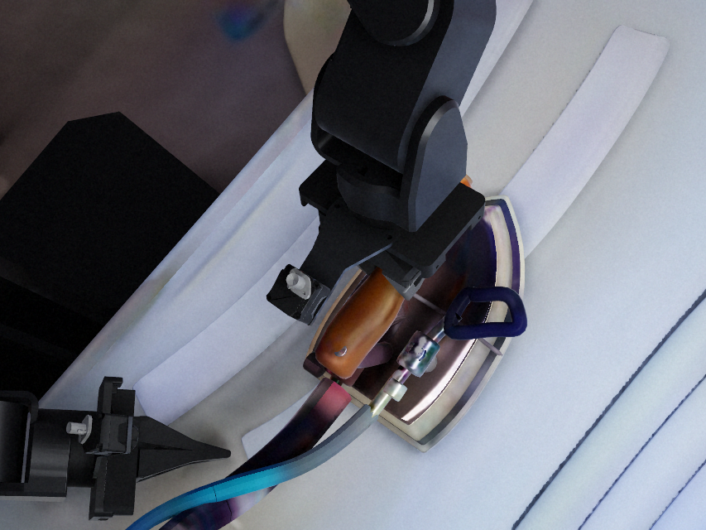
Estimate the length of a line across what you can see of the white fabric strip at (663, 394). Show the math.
Real size ≈ 3.6 cm
Edges: (638, 372), (678, 407)
Size in the image = √((678 - 638)² + (407 - 372)²) = 53 px
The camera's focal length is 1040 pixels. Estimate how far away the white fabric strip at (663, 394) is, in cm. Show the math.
Depth = focal length · real size / size in the image = 1040 · 3.6 / 53 = 70.6 cm
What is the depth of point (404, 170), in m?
0.567
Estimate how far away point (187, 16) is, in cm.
190.1
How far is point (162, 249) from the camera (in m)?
1.474
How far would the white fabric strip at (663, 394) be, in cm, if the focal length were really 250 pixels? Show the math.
Depth = focal length · real size / size in the image = 250 · 3.6 / 53 = 17.0 cm
